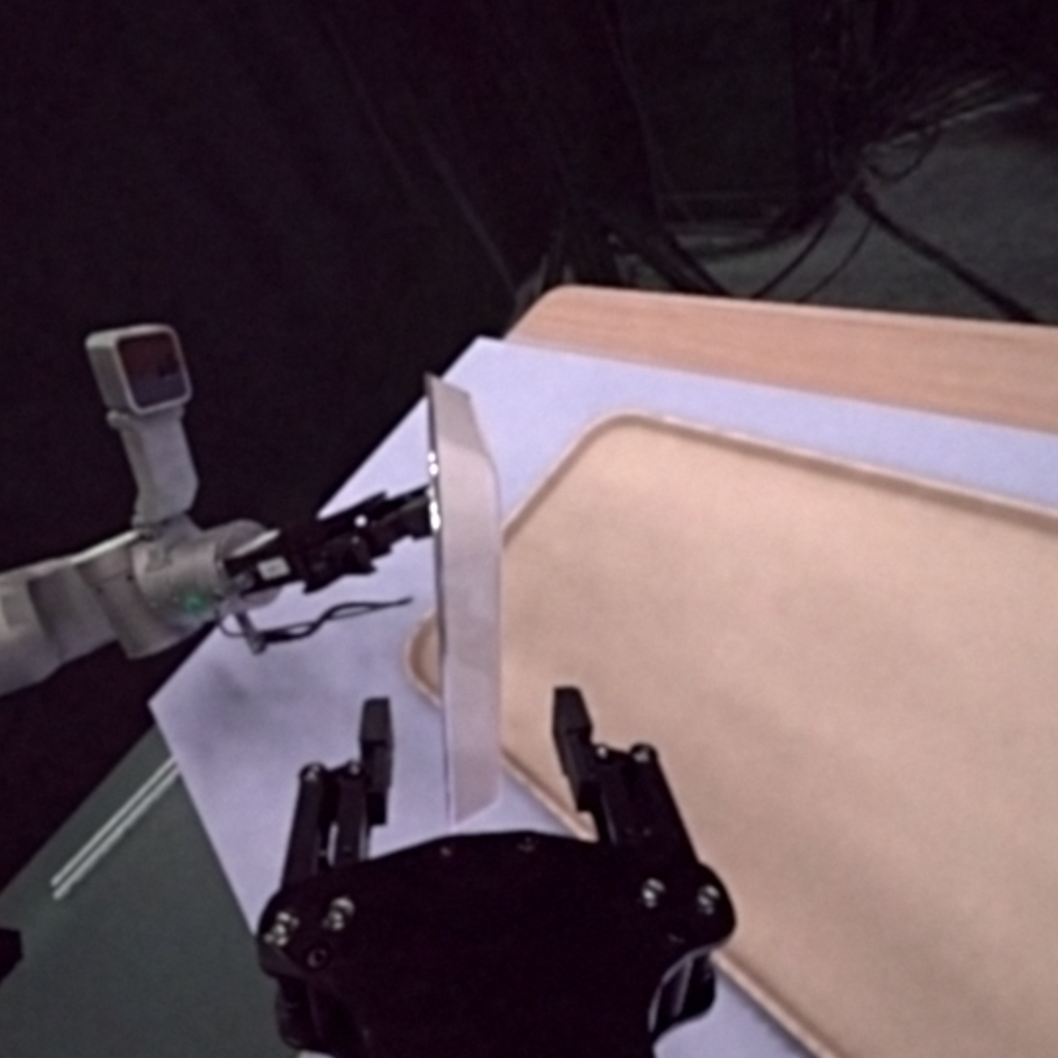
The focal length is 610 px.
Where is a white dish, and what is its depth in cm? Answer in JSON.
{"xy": [462, 639], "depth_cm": 17.6}
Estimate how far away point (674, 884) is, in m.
0.119
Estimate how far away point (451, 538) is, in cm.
16.2
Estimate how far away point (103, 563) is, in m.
0.412
